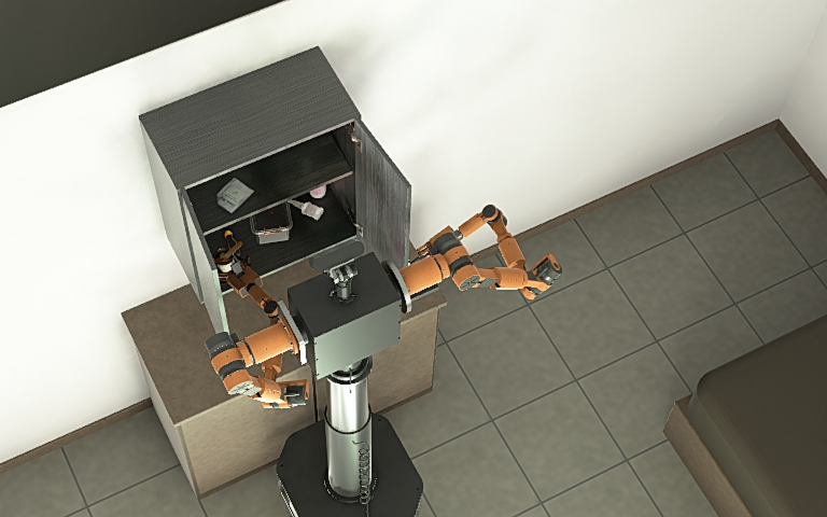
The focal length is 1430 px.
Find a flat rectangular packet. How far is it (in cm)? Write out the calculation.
Pixel: (235, 192)
Opposite edges: (221, 206), (244, 184)
Apparent span = √((244 − 221)² + (206 − 184)²) = 32 px
Real span ≈ 10.7 cm
Depth = focal length × real span ÷ apparent span = 1430 × 10.7 ÷ 32 = 478.2 cm
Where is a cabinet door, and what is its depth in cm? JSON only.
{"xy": [204, 262], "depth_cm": 419.7}
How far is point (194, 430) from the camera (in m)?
5.082
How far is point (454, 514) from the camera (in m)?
5.633
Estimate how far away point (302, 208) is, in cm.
492.4
